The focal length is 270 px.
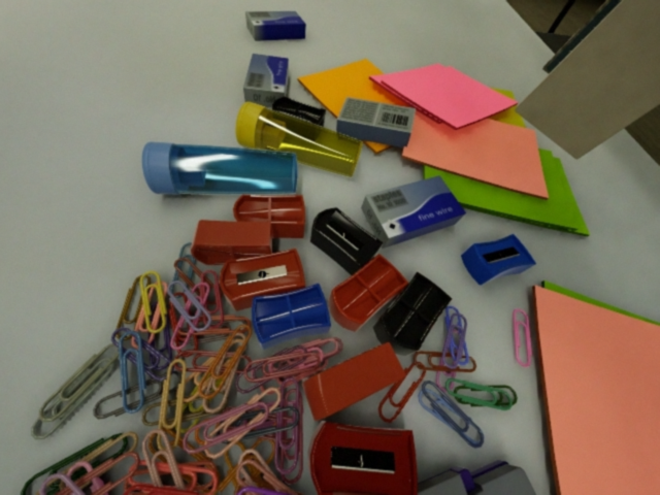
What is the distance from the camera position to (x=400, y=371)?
10.0 centimetres

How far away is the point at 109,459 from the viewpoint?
0.087 metres

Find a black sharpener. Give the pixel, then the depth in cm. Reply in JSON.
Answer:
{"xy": [341, 243], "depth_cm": 13.6}

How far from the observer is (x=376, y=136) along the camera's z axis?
18.8cm

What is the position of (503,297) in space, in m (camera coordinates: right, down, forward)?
(0.094, 0.027, 0.146)

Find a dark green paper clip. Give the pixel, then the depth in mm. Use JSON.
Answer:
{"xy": [499, 390], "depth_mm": 117}

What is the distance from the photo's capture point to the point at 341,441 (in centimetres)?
9.4

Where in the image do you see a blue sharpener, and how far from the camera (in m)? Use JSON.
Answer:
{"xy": [475, 262], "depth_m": 0.144}

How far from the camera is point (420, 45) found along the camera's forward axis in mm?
302

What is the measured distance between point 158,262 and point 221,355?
59 millimetres

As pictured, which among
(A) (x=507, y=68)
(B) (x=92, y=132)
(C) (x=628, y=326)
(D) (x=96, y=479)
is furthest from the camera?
(A) (x=507, y=68)

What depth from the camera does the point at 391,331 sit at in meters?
0.118

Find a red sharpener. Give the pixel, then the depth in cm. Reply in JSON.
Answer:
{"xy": [366, 375], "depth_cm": 9.8}

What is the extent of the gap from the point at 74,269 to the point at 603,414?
243mm

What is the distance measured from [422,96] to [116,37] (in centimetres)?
26.1

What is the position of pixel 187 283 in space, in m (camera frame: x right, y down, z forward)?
(-0.065, 0.016, 0.124)

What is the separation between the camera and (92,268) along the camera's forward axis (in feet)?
0.411

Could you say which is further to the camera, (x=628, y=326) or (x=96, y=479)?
(x=628, y=326)

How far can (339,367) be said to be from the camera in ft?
0.323

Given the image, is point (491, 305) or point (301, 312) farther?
point (491, 305)

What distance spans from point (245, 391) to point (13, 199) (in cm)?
15.6

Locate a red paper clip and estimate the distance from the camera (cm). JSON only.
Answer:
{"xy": [184, 470], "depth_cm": 8.9}
